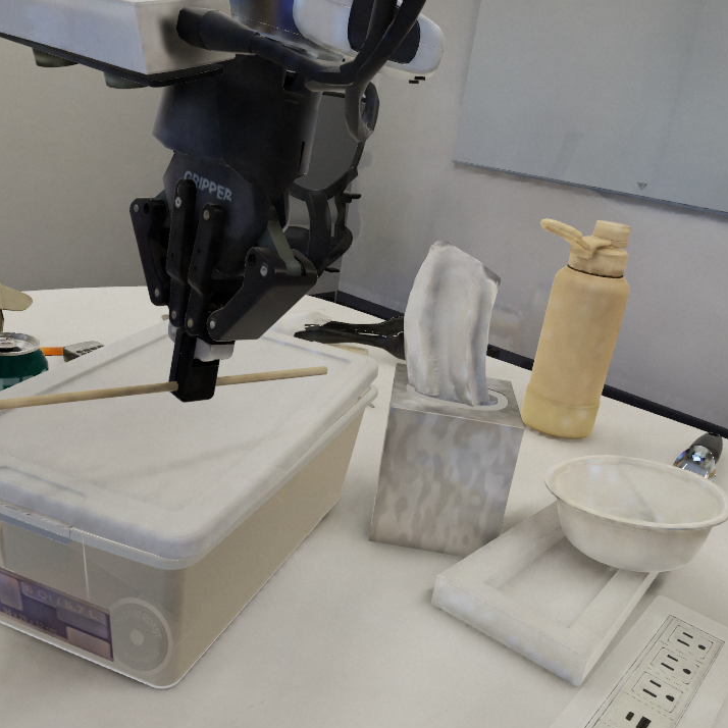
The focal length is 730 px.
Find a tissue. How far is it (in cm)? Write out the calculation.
Location: (452, 277)
Edge pixels: (443, 395), (457, 248)
Apparent size = √((457 - 443)² + (395 - 248)²) = 148 px
Physical size ≈ 12.6 cm
Depth = focal length × physical size / apparent size = 730 × 12.6 / 148 = 62.1 cm
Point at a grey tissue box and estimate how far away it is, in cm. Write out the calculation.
Location: (418, 491)
Edge pixels: (382, 451), (513, 473)
Apparent size = √((513 - 382)² + (473 - 451)²) = 133 px
Physical size ≈ 11.0 cm
Depth = focal length × physical size / apparent size = 730 × 11.0 / 133 = 60.4 cm
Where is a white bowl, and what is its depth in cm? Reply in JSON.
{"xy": [655, 520], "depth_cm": 68.7}
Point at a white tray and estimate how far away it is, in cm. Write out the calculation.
Location: (516, 606)
Edge pixels: (484, 545), (614, 636)
Apparent size = √((614 - 484)² + (636 - 545)²) = 159 px
Physical size ≈ 12.1 cm
Depth = focal length × physical size / apparent size = 730 × 12.1 / 159 = 55.6 cm
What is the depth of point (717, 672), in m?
0.542
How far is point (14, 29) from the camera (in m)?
0.291
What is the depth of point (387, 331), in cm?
118.9
